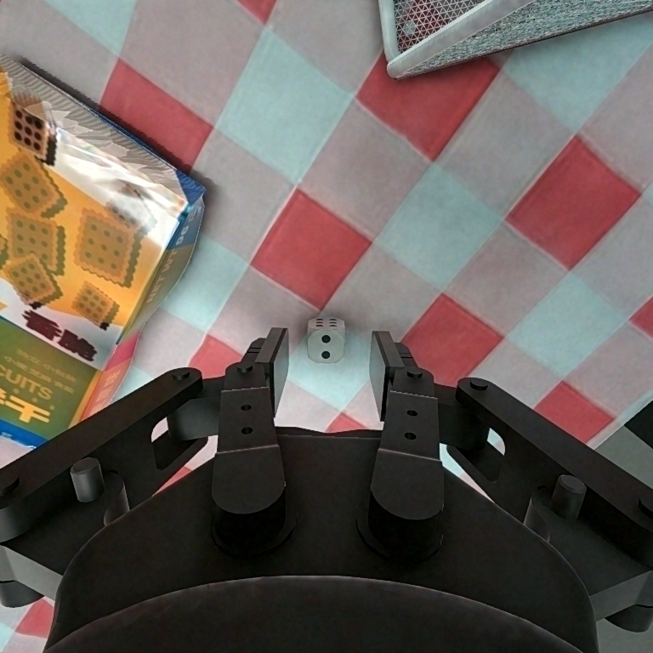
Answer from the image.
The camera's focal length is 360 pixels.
Pixel (264, 485) and the small white die @ (326, 330): distance? Measure in inches. Just the number.

4.1

9.1 inches — is the wire mesh holder @ (429, 50) closer than that to the camera? (yes/no)

yes

Please tell me the depth of pixel (264, 485) as seen from the camera. Measure in inches. Just the number.

2.4

